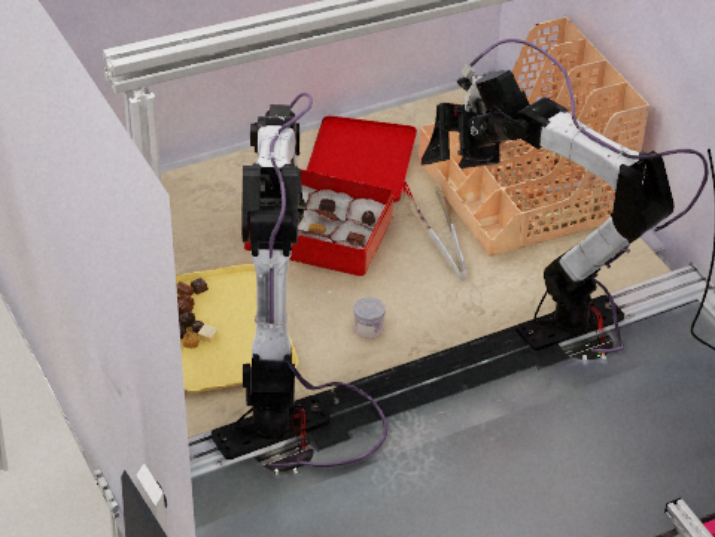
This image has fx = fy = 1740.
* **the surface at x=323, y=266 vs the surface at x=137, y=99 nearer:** surface at x=137, y=99
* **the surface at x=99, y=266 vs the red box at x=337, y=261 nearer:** surface at x=99, y=266
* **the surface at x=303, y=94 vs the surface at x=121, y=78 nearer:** surface at x=121, y=78
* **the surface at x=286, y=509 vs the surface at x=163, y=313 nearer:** surface at x=163, y=313
